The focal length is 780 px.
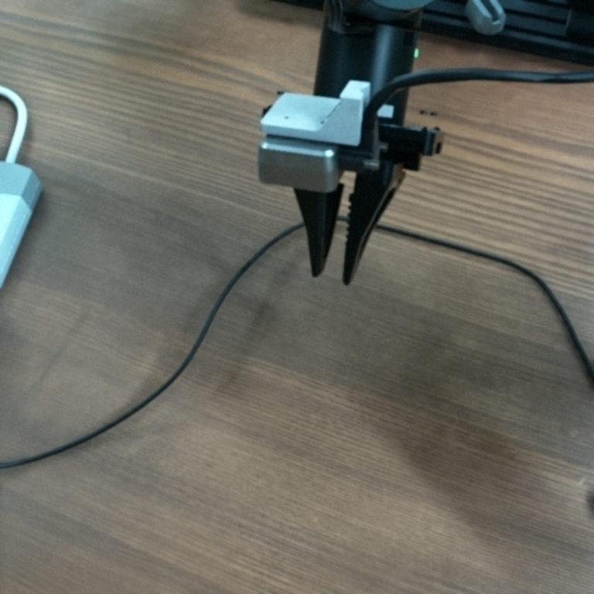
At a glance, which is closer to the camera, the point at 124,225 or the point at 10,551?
the point at 10,551

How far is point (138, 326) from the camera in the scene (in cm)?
59.2

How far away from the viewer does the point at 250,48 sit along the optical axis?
2.375 ft

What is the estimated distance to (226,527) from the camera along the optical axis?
515mm

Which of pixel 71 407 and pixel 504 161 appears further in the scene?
pixel 504 161

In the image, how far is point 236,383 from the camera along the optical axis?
22.20 inches

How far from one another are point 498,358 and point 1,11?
0.584 metres

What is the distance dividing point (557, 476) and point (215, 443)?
0.757 feet

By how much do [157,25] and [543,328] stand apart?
17.99 inches

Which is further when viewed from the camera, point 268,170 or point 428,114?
point 428,114

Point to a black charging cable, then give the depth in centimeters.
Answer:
(148, 401), 54.4 centimeters

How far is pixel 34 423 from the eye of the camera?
0.560 metres

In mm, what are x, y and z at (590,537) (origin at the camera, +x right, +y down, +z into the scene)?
(186, 152, 496)

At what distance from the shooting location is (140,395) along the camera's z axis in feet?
1.852

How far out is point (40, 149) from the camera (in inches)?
26.87

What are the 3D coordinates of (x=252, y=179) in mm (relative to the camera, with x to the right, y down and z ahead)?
(-37, -97, 651)

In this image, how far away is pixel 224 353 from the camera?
576mm

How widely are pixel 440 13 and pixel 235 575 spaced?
0.514 metres
